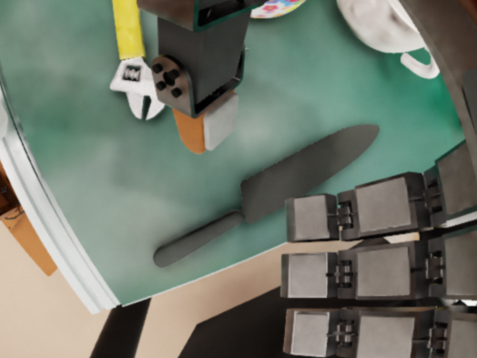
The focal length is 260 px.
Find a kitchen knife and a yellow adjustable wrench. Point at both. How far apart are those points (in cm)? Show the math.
Kitchen knife: at (325, 158), depth ≈ 22.5 cm
Yellow adjustable wrench: at (129, 37), depth ≈ 18.4 cm
Offset in the image plane ≈ 20.8 cm
Depth offset = 22.5 - 18.4 = 4.1 cm
Straight-line distance = √(offset in the image plane² + depth offset²) = √(20.8² + 4.1²) = 21.2 cm
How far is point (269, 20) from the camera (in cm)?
18.8
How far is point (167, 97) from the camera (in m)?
0.096
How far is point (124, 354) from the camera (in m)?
0.482
